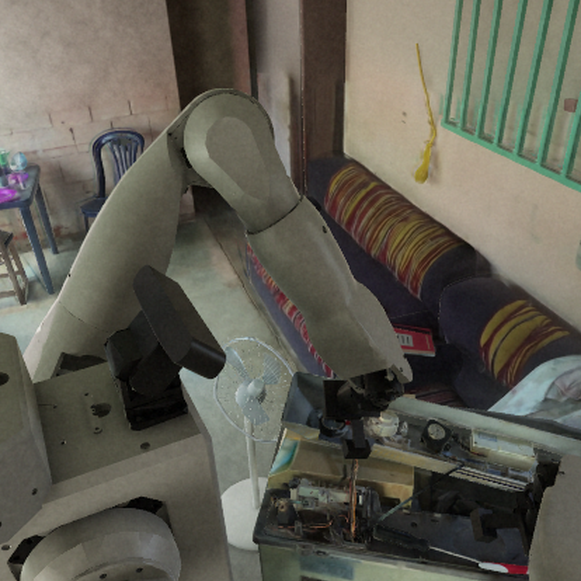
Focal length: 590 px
Operator: How much distance separates the camera from the white floor fan at (247, 397) (metres)?
Robot: about 2.03 meters
Operator: what depth is point (493, 334) at
[metres]
Robot: about 2.37 meters
Operator: does point (512, 91) sit closer to the lens than point (372, 482) does
Return a boolean.
Robot: false
Operator: the depth at the black handled screwdriver at (407, 542) (metres)?
Robot: about 0.97 meters
Operator: Point (233, 503) is how far from the camera (metres)?
Robot: about 2.51 meters
Operator: Please determine whether point (578, 302) is closer to the camera than point (512, 497). Return a boolean.
Robot: false
Operator: How far off is point (528, 145) from whoever took this picture (metres)?
Robot: about 2.39 meters
